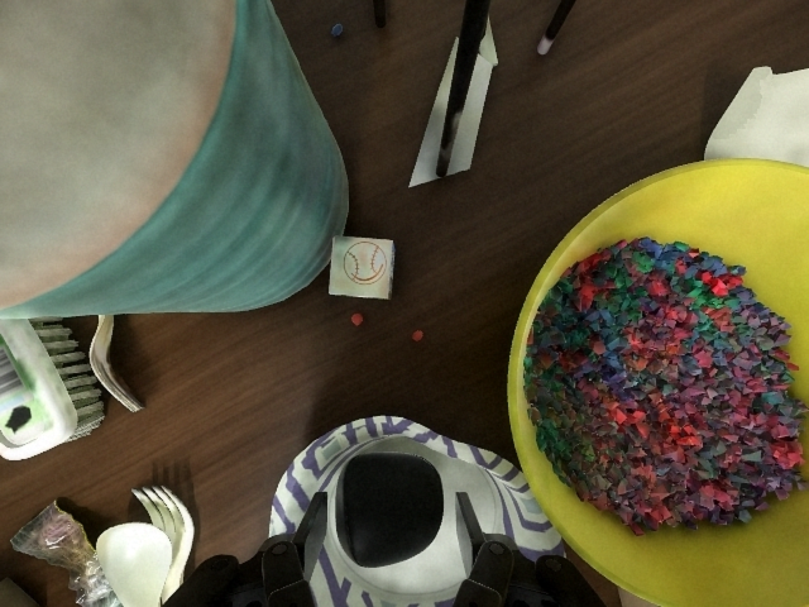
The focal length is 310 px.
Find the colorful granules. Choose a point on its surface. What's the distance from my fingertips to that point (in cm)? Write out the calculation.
Where the fingertips would meet: pixel (392, 502), depth ≈ 16.5 cm
Colorful granules: pixel (702, 431), depth ≈ 15.1 cm
Ahead = object depth - fingertip depth = 15.1 - 16.5 = -1.4 cm
Right of the fingertips ≈ 15.1 cm
Down from the fingertips ≈ -4.4 cm
Distance = sqrt(ahead^2 + right^2 + down^2) = sqrt((-1.4)^2 + 15.1^2 + (-4.4)^2) = 15.8 cm
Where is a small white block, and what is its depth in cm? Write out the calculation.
Pixel: (360, 272)
Edge pixels: (331, 264), (392, 269)
Span in pixels = sqrt((392 - 331)^2 + (269 - 264)^2) = 61 px
Physical span ≈ 3.1 cm
Distance from the camera = focal length * physical span / span in pixels = 310 * 3.1 / 61 = 15.8 cm
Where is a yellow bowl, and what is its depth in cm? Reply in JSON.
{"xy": [745, 199], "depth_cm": 13.1}
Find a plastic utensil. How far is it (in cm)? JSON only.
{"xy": [183, 529], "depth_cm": 18.3}
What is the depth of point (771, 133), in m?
0.179
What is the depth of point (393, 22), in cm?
18.5
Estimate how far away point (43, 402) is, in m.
0.156
